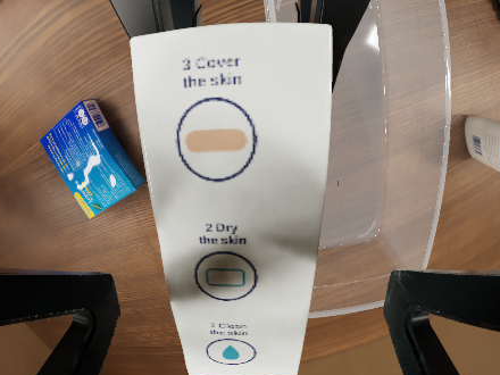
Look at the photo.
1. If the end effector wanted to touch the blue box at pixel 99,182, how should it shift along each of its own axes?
Left 0.164 m, up 0.006 m and forward 0.196 m
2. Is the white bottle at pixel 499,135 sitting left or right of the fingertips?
Right
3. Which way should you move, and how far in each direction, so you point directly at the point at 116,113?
Left 0.148 m and up 0.080 m
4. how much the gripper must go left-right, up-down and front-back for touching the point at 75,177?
Left 0.196 m, up 0.011 m and forward 0.194 m
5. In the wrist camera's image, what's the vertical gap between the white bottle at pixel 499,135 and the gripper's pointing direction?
Up 0.059 m
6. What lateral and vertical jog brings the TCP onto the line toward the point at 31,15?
Left 0.276 m and up 0.215 m
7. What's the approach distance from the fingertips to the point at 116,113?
0.209 m
